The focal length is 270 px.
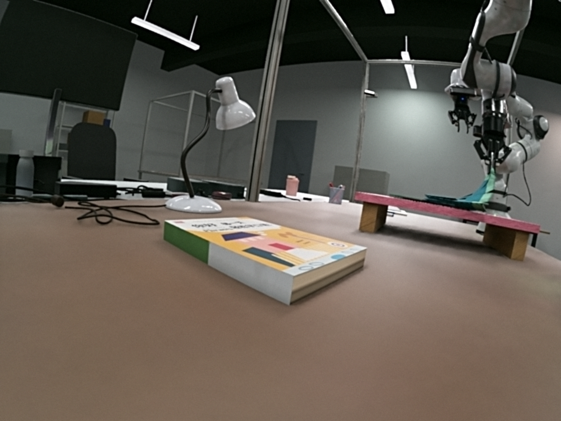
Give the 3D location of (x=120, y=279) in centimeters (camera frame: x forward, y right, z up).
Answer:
(20.7, -14.0, -6.1)

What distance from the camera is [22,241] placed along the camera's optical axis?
223 millimetres

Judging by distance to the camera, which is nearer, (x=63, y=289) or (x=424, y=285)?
(x=63, y=289)

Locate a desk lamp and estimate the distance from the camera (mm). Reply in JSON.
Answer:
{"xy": [231, 107], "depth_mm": 657}

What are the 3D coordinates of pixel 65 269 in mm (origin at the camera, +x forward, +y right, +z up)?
(195, -200, -54)

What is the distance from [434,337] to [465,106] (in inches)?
46.45

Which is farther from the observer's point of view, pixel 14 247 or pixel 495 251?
pixel 495 251

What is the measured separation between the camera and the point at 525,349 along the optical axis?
0.138m

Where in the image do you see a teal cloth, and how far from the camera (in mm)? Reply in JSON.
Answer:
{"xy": [462, 203], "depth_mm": 537}

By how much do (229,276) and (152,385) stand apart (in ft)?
0.536

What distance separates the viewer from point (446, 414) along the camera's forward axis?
0.305 ft

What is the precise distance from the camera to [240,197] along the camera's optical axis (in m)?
1.114

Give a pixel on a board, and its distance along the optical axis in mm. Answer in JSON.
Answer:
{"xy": [502, 231], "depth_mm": 589}

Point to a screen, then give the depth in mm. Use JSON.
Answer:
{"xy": [62, 69], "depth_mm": 584}

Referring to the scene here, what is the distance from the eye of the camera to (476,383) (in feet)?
0.368

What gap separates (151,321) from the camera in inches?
6.19

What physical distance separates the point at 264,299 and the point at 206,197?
2.824 ft

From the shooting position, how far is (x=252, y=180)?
3.447 feet

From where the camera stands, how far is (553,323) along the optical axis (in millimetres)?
170

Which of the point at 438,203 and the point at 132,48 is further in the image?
the point at 132,48

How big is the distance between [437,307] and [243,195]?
0.951 meters
